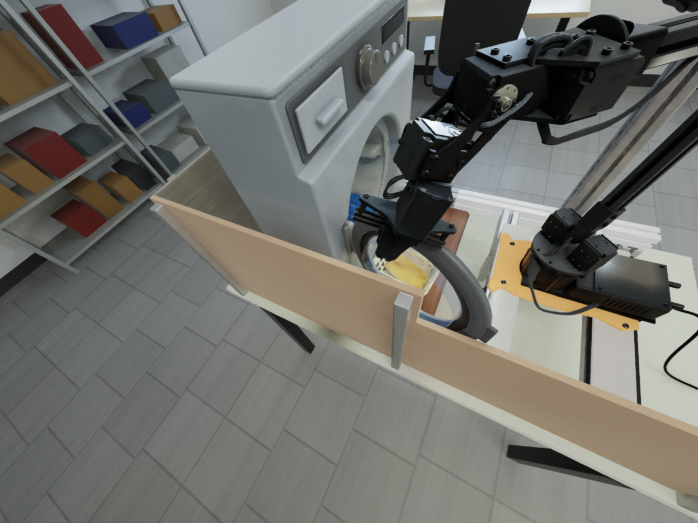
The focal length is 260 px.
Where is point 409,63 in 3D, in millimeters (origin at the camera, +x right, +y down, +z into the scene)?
(107, -352, 460)

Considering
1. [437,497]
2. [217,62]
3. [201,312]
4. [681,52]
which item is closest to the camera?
[681,52]

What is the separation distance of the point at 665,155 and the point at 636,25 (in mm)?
219

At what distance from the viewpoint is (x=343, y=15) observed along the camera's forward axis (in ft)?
1.041

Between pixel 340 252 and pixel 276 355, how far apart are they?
1.216 m

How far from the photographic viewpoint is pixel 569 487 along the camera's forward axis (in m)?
1.010

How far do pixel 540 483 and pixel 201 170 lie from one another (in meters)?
1.618

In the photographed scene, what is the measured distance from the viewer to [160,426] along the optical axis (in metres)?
1.319

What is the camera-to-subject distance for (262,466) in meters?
1.169

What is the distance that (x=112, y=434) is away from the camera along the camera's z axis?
1.325 metres

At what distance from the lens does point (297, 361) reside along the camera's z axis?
1.418 metres

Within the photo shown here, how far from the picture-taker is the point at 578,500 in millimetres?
987

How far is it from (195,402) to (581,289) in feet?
5.552

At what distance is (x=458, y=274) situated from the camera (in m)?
0.284

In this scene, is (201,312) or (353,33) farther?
(201,312)

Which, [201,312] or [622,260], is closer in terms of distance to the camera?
[622,260]

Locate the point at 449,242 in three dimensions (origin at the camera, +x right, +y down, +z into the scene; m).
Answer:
(0.270, -0.050, 0.687)

